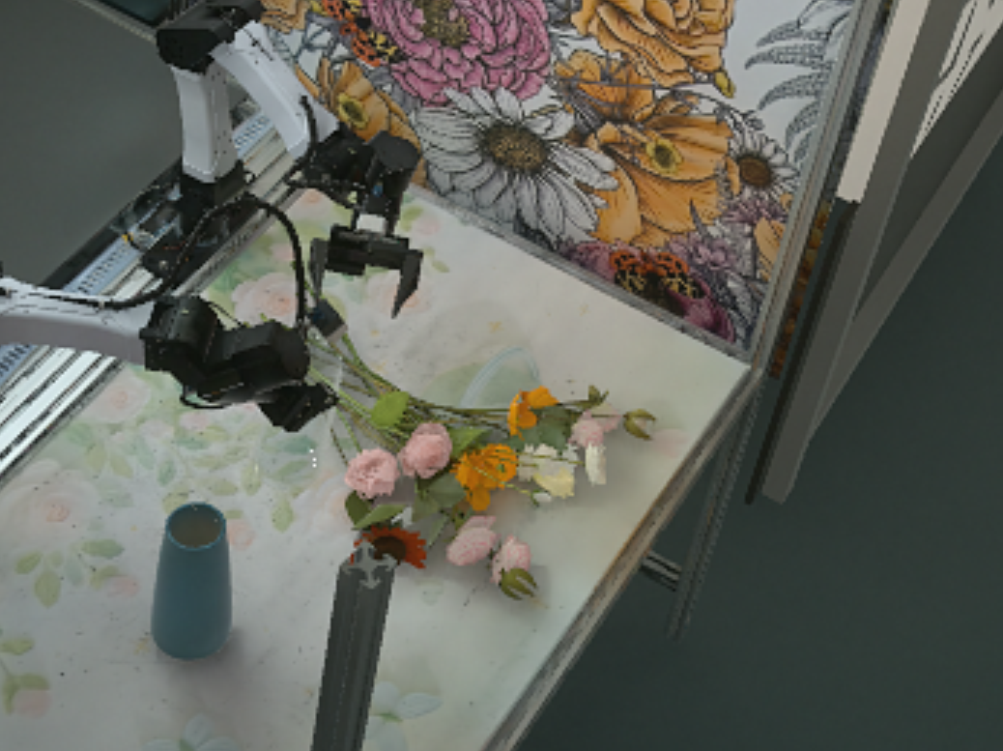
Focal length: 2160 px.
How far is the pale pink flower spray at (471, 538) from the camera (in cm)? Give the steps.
Physical size ≈ 21.4 cm
Opposite edges: (414, 481), (527, 594)
Size in pixels = √((527 − 414)² + (594 − 481)²) = 160 px
Depth = focal length × physical size / size in pixels = 2160 × 21.4 / 160 = 288.9 cm
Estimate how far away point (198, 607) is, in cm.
254.9
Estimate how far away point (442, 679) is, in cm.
267.8
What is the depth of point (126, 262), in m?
3.045
